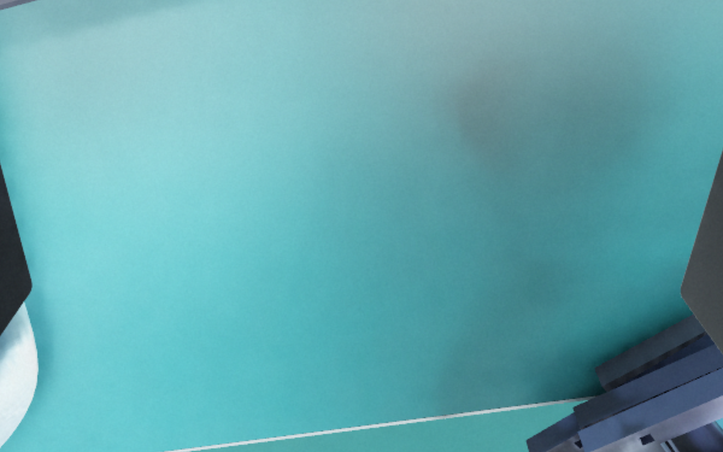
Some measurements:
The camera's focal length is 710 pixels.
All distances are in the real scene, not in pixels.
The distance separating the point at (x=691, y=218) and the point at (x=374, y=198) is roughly 7.8 centimeters.
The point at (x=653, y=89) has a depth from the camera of 16.6 centimeters.
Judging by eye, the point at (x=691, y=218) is 18.2 centimeters from the camera.
